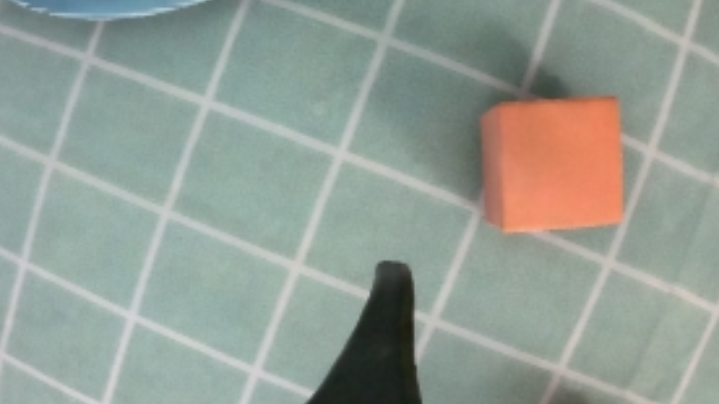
How should I move, left or right, to get my gripper in line with the point at (256, 113)? Use a full sentence. To grasp the point at (256, 113), the jaws have to slide left.
How far off are the gripper fingertips from the orange cube at (530, 170)? Use a full sentence. Distance from the claw tips to the orange cube at (530, 170) is estimated at 51 millimeters.
Estimate how much forward motion is left before the fingertips come level with the point at (256, 113). Use a full sentence. The remaining forward travel before the fingers are even with the point at (256, 113) is 95 millimeters.
